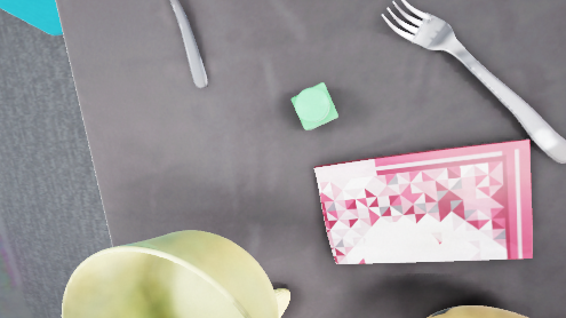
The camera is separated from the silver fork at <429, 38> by 19.9 centimeters.
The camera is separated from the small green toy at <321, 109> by 18.2 centimeters.
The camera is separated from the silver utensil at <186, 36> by 24.3 centimeters.
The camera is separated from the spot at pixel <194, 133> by 26.4 centimeters.
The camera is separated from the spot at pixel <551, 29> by 18.2 centimeters.
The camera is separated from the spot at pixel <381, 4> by 20.6 centimeters.
